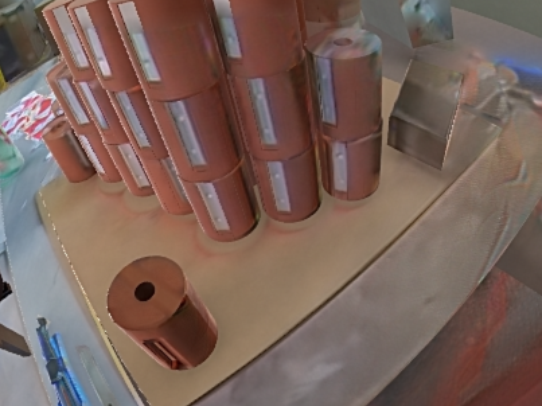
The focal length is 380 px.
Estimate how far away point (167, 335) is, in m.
0.301
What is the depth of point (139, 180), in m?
0.523
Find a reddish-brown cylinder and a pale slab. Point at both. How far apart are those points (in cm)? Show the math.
Reddish-brown cylinder: at (275, 104), depth ≈ 34.3 cm
Pale slab: at (62, 305), depth ≈ 43.4 cm
Gap across the image ≈ 35.8 cm
Depth gap = 43.4 - 34.3 = 9.1 cm
Straight-line distance = √(gap across the image² + depth gap²) = √(35.8² + 9.1²) = 36.9 cm
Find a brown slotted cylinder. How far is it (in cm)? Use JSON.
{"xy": [179, 326], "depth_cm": 30.5}
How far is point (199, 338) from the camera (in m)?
0.336
